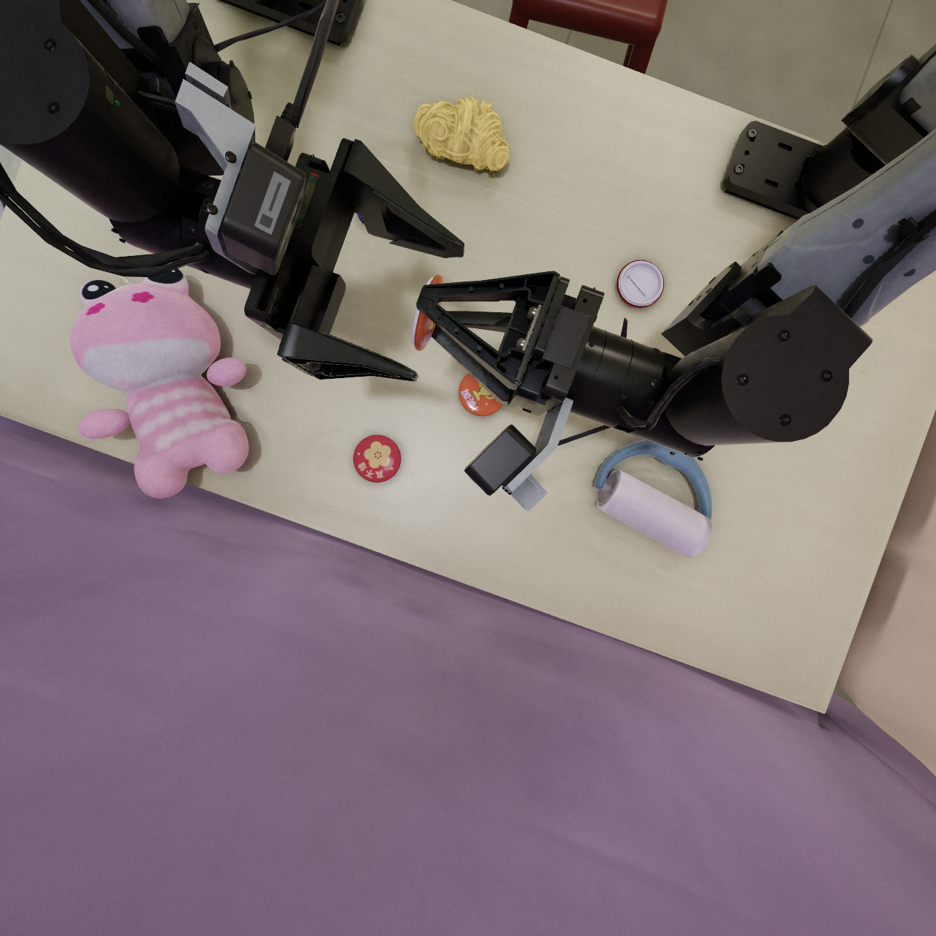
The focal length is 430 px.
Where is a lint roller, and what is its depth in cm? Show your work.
Location: (629, 491)
Edge pixels: (605, 460), (711, 519)
Size in pixels = √((711 − 605)² + (519 − 460)²) = 121 px
Physical size ≈ 12.2 cm
Depth = focal length × physical size / size in pixels = 430 × 12.2 / 121 = 43.4 cm
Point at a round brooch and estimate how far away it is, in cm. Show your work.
Location: (382, 462)
Edge pixels: (353, 458), (401, 458)
Size in pixels = 401 − 353 = 48 px
Physical size ≈ 5.0 cm
Depth = focal length × physical size / size in pixels = 430 × 5.0 / 48 = 44.8 cm
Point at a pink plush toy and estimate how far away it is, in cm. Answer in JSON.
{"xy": [176, 342], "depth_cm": 38.9}
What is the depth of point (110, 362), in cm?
37.6
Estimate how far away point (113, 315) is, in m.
0.374
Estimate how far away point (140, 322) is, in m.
0.376
